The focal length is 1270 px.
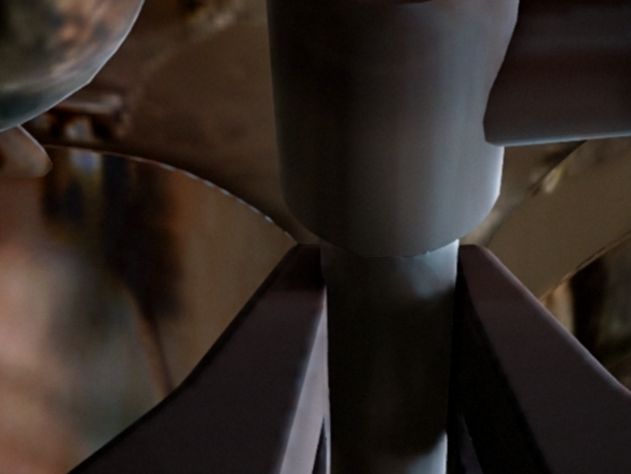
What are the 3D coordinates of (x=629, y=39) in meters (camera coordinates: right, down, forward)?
(0.019, -0.012, 0.076)

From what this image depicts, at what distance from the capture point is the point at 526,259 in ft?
1.473

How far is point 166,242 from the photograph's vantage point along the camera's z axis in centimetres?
43.9

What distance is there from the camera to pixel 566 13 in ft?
0.253

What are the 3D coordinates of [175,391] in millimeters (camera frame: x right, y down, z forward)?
(-8, 9, 76)

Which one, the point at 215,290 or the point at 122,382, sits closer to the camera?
the point at 122,382

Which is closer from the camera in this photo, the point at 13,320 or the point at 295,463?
the point at 295,463

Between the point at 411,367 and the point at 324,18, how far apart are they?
3.6 centimetres

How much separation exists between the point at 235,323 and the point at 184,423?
1.7 centimetres

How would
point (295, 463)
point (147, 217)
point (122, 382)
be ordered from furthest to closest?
point (147, 217) → point (122, 382) → point (295, 463)

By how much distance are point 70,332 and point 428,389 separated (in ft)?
1.048

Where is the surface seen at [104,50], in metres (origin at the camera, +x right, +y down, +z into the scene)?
(-0.058, -0.051, 0.349)

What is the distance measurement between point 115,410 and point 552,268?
0.152 metres

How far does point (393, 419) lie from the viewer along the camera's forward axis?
0.342 feet

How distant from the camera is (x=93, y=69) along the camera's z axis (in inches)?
14.16

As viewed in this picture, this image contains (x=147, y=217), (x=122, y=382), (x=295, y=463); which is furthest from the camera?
(x=147, y=217)

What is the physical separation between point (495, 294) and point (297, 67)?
1.02 inches

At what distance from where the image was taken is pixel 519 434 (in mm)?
70

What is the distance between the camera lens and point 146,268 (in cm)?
43.0

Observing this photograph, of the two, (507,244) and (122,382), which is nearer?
(122,382)

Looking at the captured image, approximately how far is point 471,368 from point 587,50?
0.025 metres

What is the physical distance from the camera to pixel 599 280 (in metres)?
0.399

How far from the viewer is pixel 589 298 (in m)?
0.401
